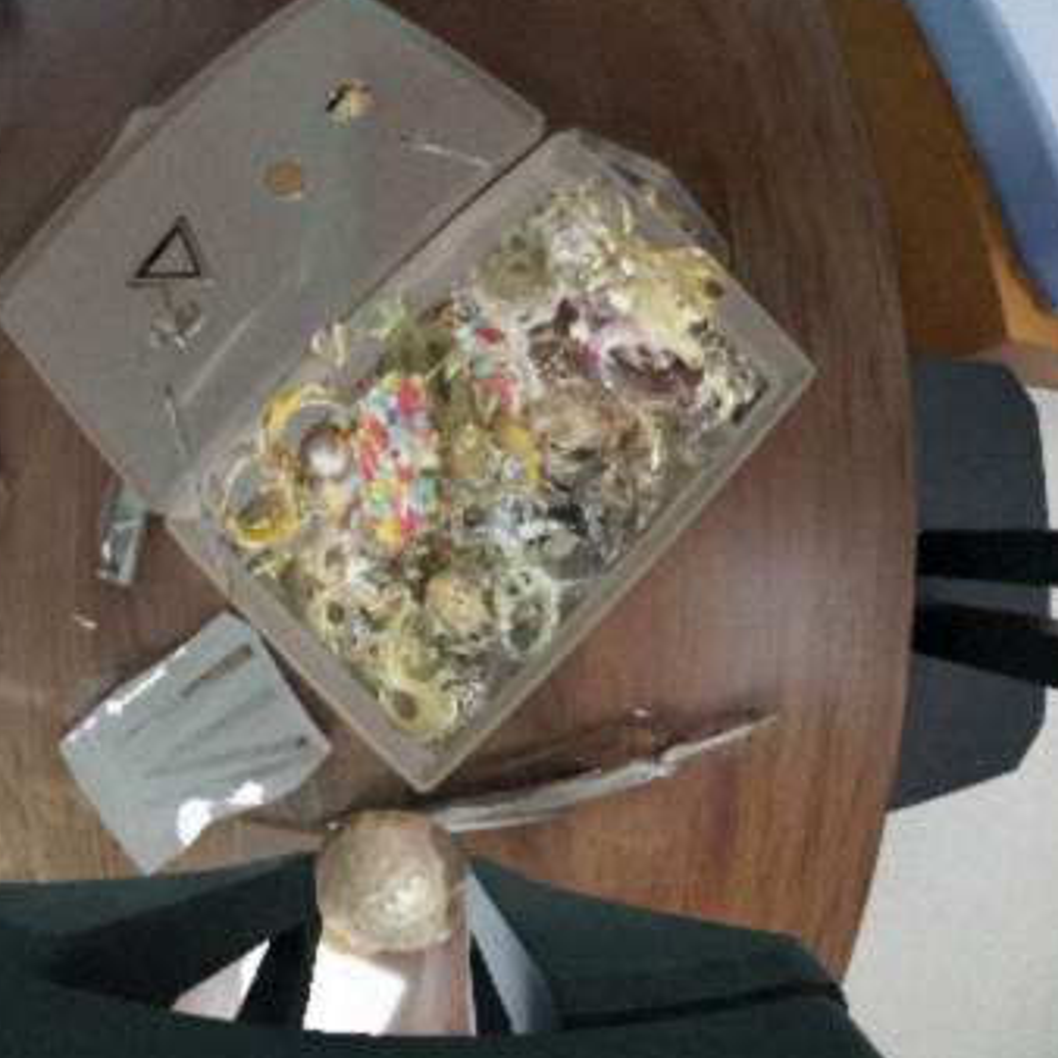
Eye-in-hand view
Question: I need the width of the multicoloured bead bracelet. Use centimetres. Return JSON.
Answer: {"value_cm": 1.7}

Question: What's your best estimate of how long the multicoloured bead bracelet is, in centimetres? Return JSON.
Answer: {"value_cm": 3.8}

